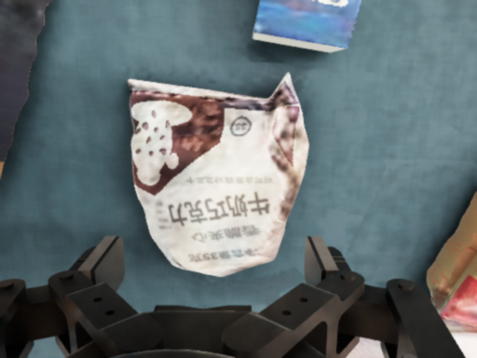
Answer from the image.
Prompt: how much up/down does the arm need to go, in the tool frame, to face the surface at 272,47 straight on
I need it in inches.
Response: Up 3.8 inches

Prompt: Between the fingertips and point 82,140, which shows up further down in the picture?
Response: The fingertips

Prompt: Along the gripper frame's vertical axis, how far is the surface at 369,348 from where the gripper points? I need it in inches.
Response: Down 3.3 inches

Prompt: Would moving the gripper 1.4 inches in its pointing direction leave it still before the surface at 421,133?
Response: Yes

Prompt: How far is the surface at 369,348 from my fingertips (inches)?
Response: ~5.2 inches

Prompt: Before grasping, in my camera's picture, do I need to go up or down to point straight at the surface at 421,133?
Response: Up

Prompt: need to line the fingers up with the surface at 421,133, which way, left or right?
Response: Right

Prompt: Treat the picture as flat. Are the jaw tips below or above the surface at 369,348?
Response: Above

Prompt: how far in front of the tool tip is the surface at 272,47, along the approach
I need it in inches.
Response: ~2.4 inches

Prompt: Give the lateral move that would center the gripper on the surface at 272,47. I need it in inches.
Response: Right 1.2 inches

